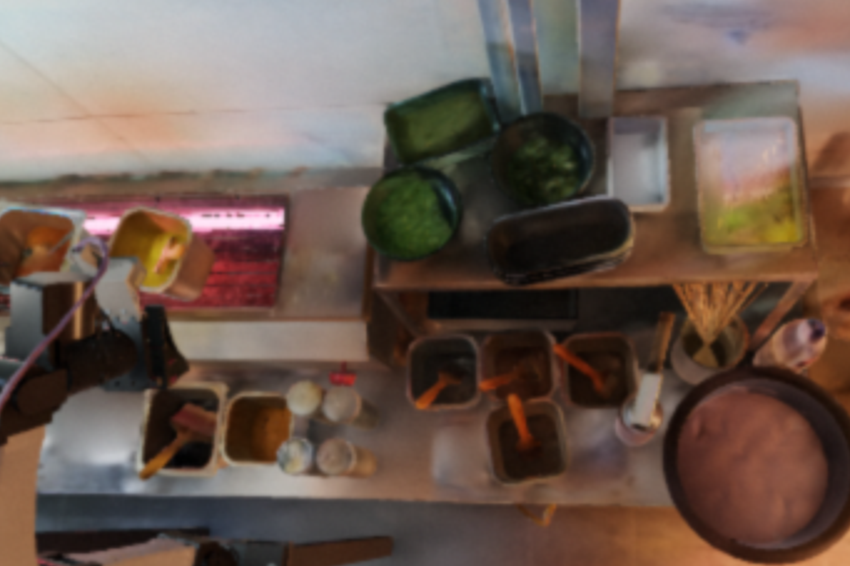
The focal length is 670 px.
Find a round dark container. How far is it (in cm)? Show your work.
Location: (736, 474)
Endpoints: (765, 366), (765, 565)
Size in pixels = 565 - 366 = 199 px
True size ~ 30.3 cm
Depth = focal length * true size / size in pixels = 670 * 30.3 / 199 = 102.0 cm
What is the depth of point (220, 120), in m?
1.111
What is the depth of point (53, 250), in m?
1.132
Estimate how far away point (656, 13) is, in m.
0.853
